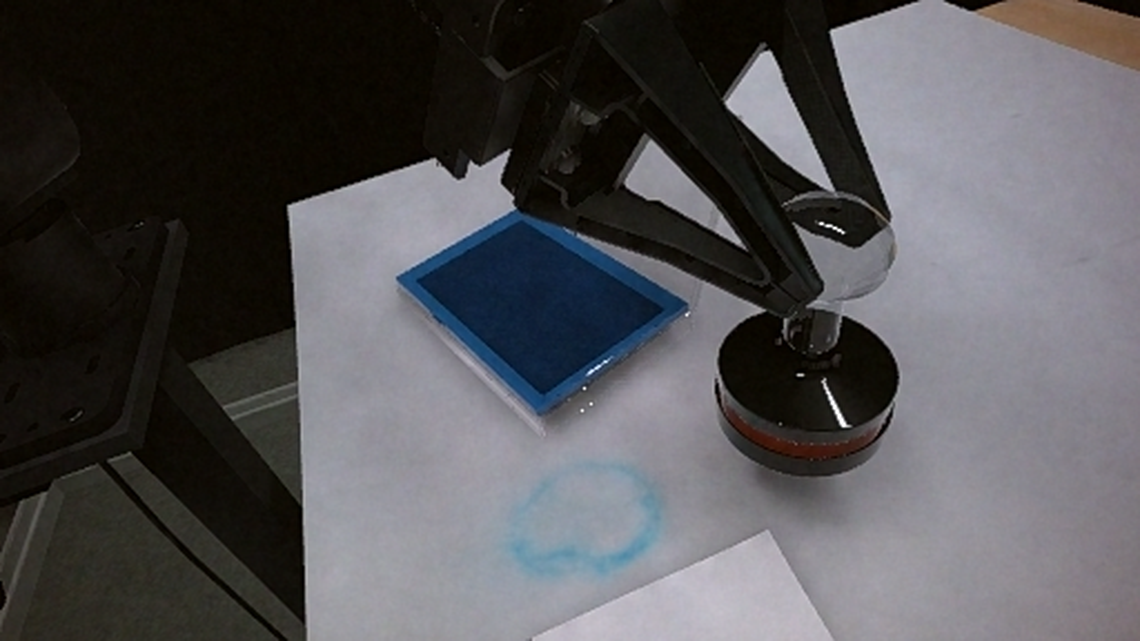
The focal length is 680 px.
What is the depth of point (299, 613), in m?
0.575
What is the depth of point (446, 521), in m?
0.258
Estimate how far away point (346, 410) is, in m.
0.311
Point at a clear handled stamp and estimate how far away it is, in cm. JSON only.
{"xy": [771, 397], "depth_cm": 19.6}
